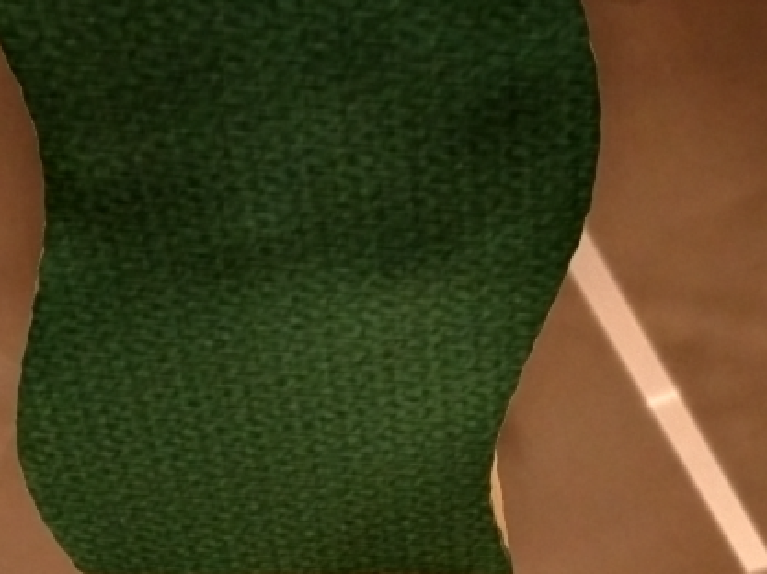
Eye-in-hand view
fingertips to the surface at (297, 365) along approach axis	2.5 cm
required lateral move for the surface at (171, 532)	left
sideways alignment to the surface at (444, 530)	right by 2.2 cm
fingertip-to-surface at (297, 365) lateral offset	left by 0.1 cm
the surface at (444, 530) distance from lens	21.3 cm
